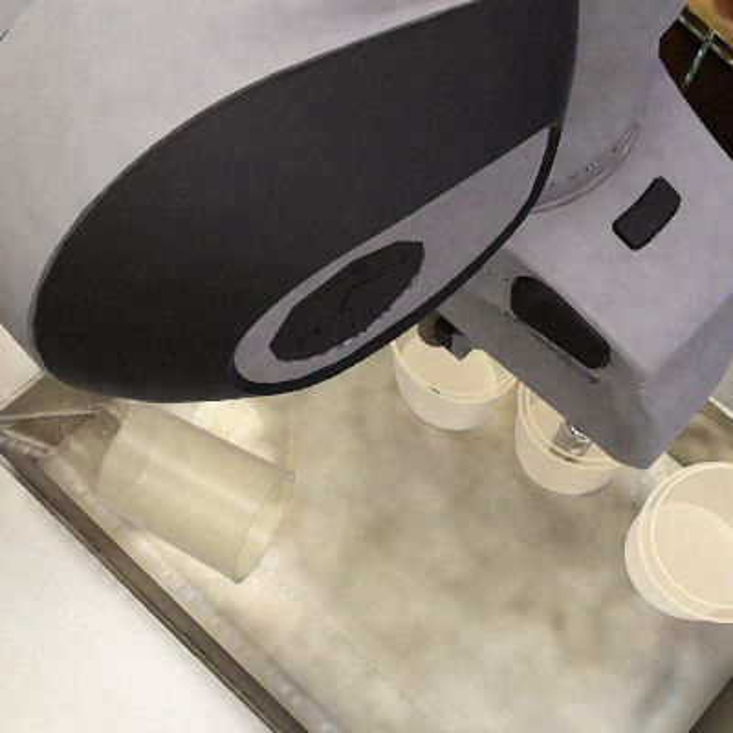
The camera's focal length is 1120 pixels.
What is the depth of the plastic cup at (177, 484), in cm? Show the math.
True size ≈ 8.7 cm
Edges: (108, 449), (274, 533)
Apparent size = √((274 - 108)² + (533 - 449)²) = 186 px
Distance = focal length × true size / apparent size = 1120 × 8.7 / 186 = 52.4 cm
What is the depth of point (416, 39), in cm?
17.1
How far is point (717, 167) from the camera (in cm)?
29.6
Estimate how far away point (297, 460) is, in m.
0.536
